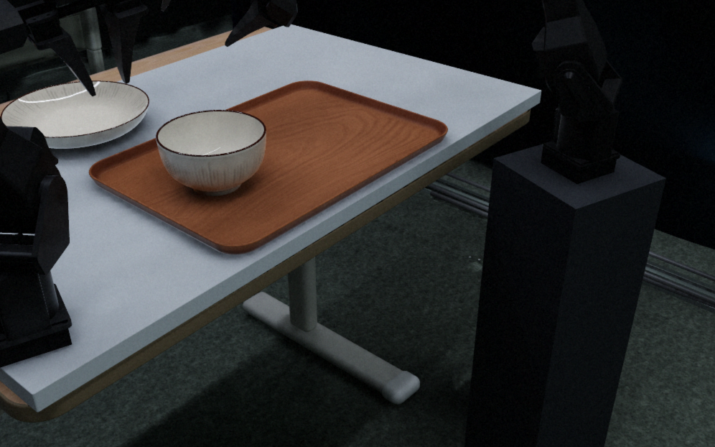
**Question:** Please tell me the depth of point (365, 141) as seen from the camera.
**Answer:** Around 97.3cm.

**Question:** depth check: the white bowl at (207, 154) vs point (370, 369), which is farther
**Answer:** Point (370, 369), by depth.

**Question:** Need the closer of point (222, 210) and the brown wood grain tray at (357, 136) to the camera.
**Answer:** That would be point (222, 210).

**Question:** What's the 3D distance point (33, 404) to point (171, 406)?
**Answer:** About 90.1cm, straight-line.

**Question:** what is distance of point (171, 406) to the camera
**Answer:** 148.3cm or so.

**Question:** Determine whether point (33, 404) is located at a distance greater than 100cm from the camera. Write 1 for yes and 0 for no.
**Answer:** 0

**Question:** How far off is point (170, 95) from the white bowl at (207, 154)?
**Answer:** The distance is about 24.7cm.

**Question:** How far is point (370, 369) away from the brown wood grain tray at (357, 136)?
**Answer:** I'd say 66.2cm.

